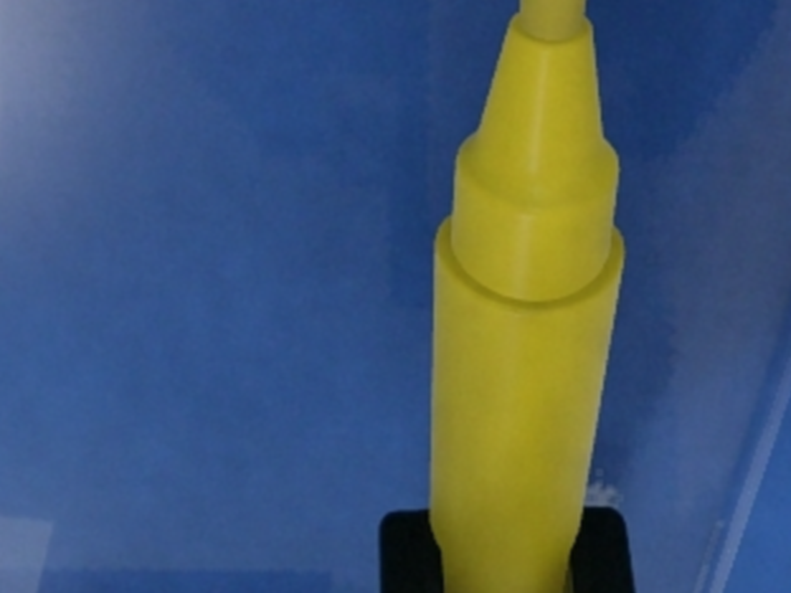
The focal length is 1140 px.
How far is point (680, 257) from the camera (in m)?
0.130
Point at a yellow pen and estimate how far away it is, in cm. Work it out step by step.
Position in the image: (526, 361)
Opposite edges: (433, 370), (605, 374)
Apparent size = sqrt((605 - 433)^2 + (374 - 370)^2) = 172 px
Real size: about 1.5 cm
Distance from the camera = focal length * real size / apparent size = 1140 * 1.5 / 172 = 9.9 cm
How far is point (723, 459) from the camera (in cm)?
15.6
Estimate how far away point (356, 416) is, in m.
0.150
